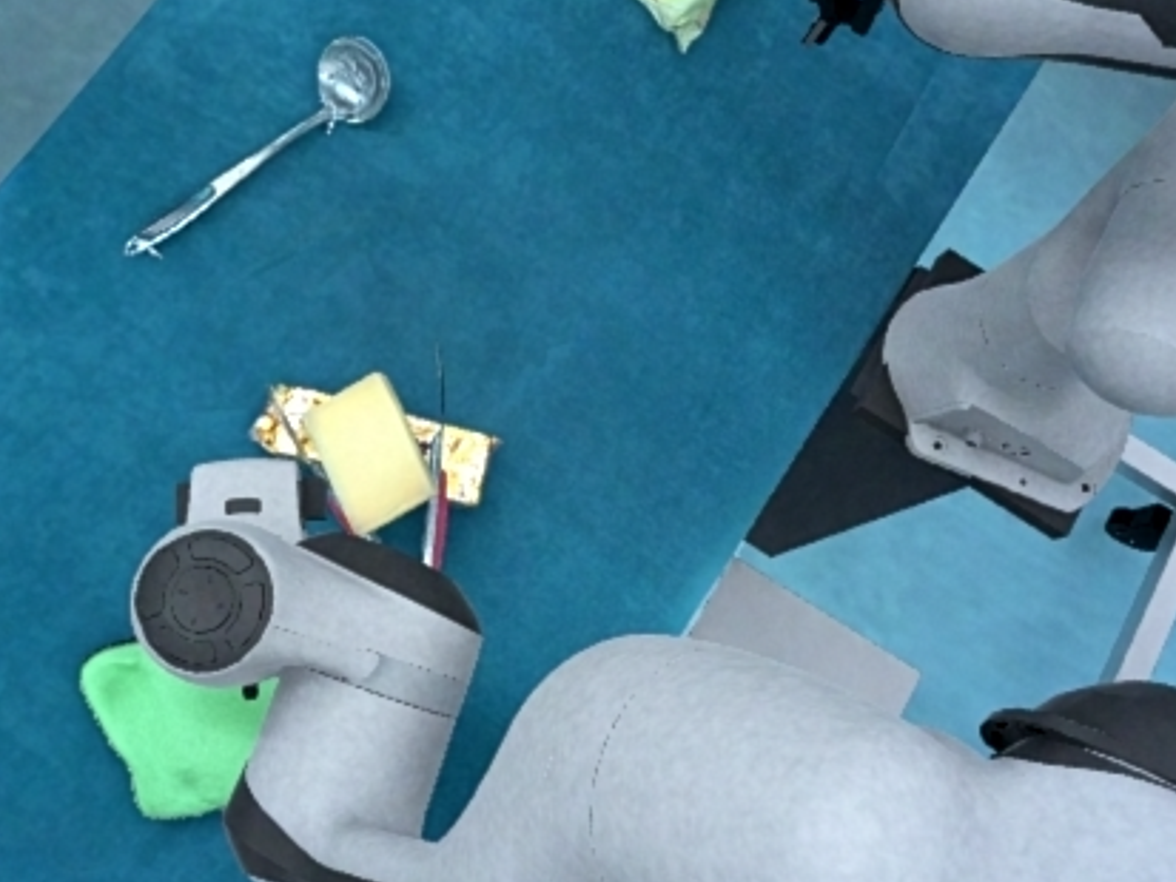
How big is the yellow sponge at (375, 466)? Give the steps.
Actual size ≈ 10.4 cm
Edge pixels: (341, 391), (398, 516)
Apparent size = √((398 − 341)² + (516 − 391)²) = 137 px
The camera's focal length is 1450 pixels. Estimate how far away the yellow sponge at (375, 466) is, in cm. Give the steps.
Distance from the camera = focal length × actual size / apparent size = 1450 × 10.4 / 137 = 110.1 cm
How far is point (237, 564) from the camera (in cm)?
70.0
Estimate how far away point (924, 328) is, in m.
1.193
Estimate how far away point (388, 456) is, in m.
1.090
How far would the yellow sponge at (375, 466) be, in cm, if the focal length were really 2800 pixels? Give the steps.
Distance from the camera = focal length × actual size / apparent size = 2800 × 10.4 / 137 = 212.6 cm
